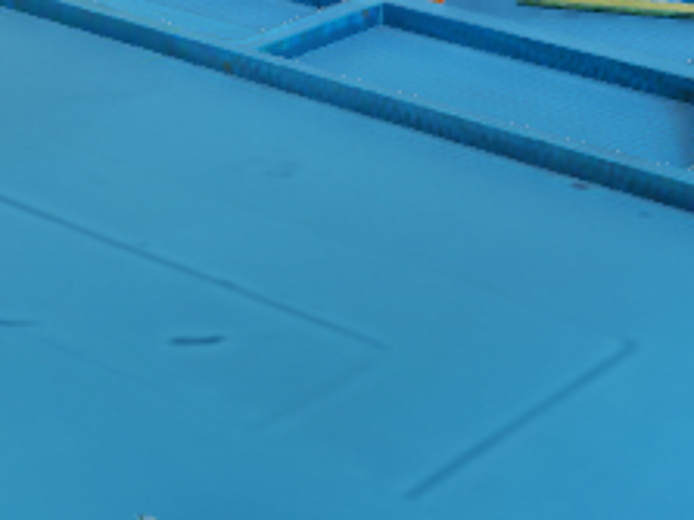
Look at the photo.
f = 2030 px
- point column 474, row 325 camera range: 24.9 centimeters
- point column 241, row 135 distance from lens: 30.5 centimeters
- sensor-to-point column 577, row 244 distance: 27.1 centimeters
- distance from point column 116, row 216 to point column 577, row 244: 6.2 centimeters
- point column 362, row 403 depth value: 23.1 centimeters
